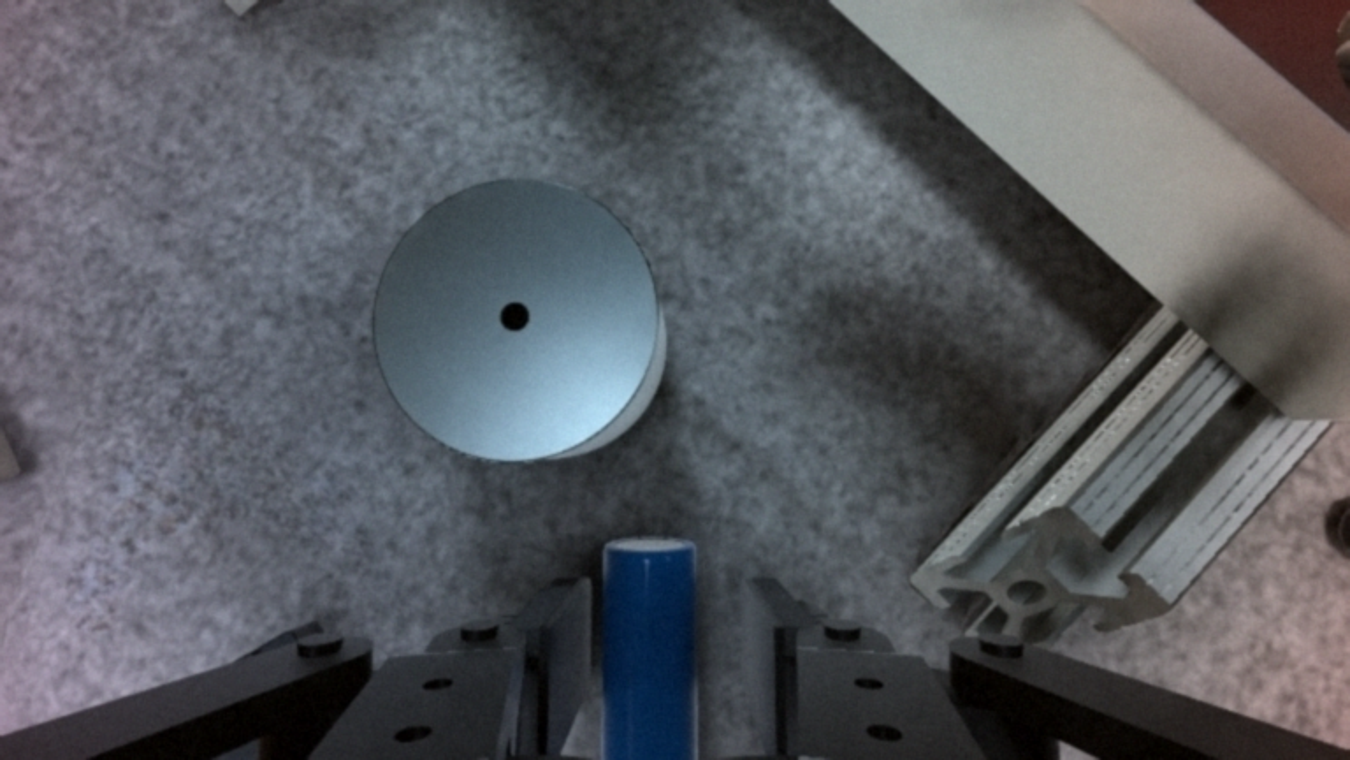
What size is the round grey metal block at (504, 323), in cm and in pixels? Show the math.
Actual size ≈ 4.9 cm
Endpoints: (374, 350), (657, 293)
Size in pixels = √((657 − 374)² + (350 − 293)²) = 289 px
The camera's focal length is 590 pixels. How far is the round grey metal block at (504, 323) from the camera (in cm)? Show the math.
Depth = focal length × actual size / size in pixels = 590 × 4.9 / 289 = 10.0 cm
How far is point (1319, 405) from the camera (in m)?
0.092
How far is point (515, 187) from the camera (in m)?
0.102
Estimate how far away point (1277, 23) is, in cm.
7.0
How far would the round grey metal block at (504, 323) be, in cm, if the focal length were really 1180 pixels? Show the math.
Depth = focal length × actual size / size in pixels = 1180 × 4.9 / 289 = 20.0 cm
